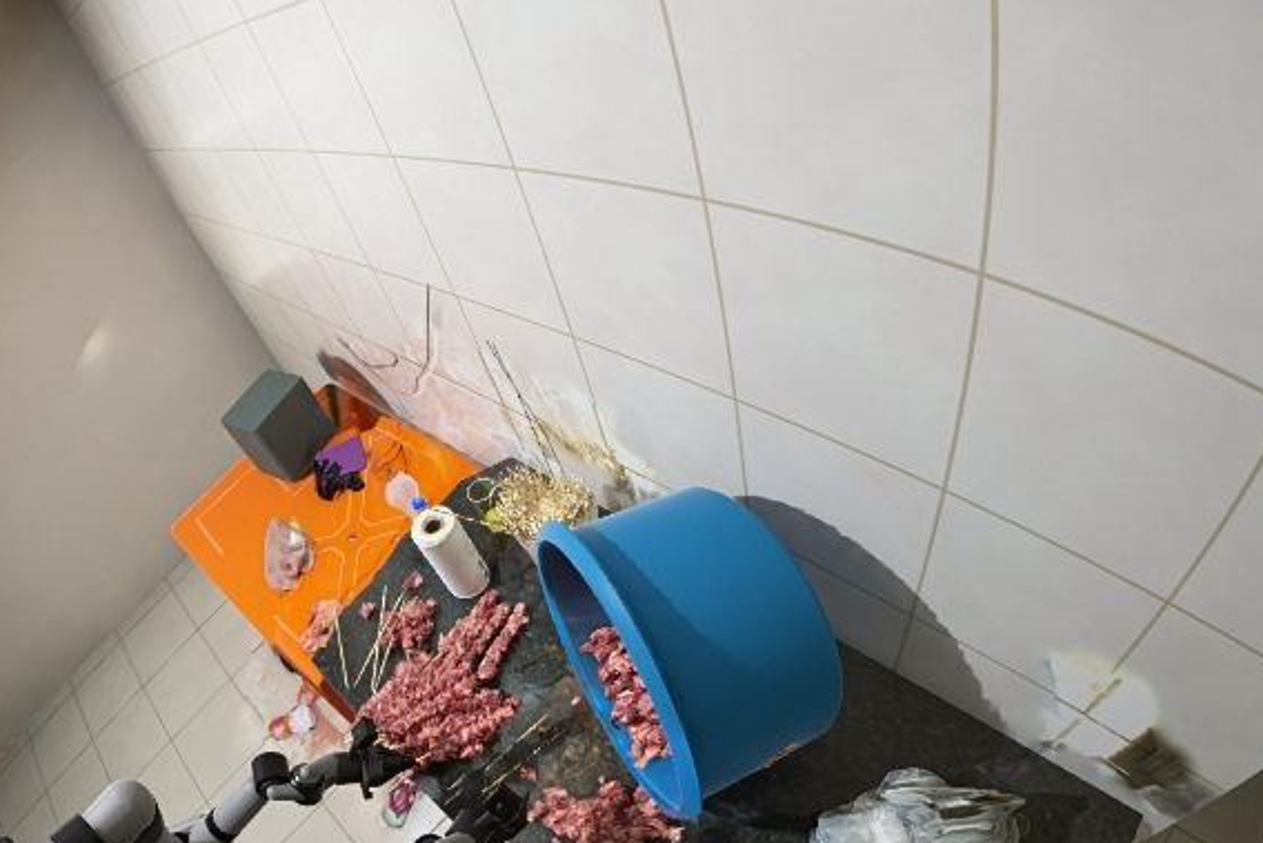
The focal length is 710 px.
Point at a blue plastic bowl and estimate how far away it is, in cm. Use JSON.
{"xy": [752, 623], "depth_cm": 84.8}
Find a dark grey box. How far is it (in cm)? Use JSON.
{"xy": [279, 443], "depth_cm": 199.4}
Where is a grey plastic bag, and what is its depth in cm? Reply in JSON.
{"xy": [899, 837], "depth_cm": 84.7}
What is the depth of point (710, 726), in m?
0.828
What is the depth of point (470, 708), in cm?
130.2
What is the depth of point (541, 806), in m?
1.163
